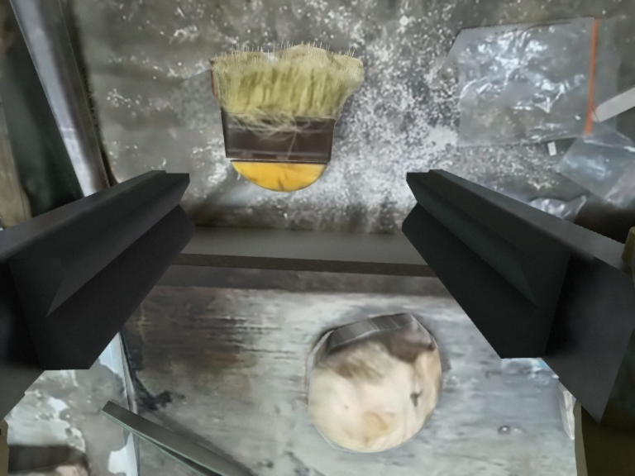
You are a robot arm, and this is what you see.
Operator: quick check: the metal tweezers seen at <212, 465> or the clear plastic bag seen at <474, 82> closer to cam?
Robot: The metal tweezers
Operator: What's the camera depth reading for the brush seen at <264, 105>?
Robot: 23.9 centimeters
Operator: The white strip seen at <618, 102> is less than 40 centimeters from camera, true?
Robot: Yes
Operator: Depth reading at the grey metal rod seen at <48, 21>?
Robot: 19.9 centimeters
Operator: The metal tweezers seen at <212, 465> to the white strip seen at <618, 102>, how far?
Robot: 32.4 centimeters
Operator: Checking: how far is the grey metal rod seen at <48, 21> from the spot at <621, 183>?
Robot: 36.4 centimeters
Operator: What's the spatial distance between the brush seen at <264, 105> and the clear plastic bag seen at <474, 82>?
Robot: 13.7 centimeters
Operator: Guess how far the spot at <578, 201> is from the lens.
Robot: 25.7 centimeters
